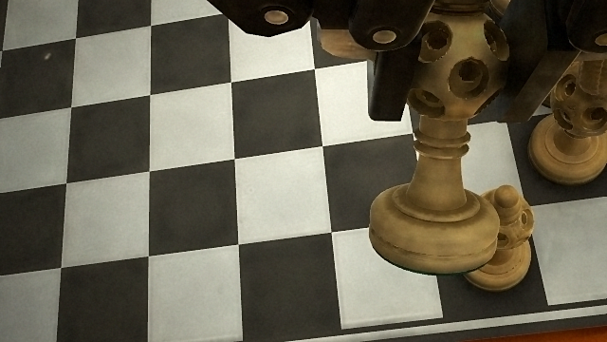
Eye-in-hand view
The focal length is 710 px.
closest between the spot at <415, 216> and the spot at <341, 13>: the spot at <341, 13>
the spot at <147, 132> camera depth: 32.8 cm
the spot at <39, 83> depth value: 35.0 cm
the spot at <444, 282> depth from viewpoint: 27.8 cm
